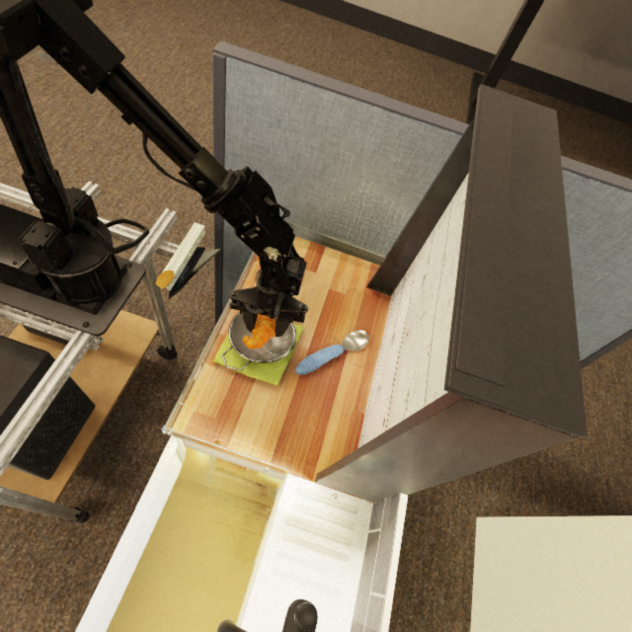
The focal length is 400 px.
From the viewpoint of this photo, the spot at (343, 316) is 65.5 cm away.
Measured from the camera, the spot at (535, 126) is 37.7 cm away.
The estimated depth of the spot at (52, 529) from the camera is 86.6 cm.
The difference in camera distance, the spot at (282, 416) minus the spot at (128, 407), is -47.1 cm.
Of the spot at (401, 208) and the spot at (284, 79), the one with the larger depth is the spot at (401, 208).
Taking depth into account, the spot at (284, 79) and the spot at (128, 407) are 85.3 cm apart.
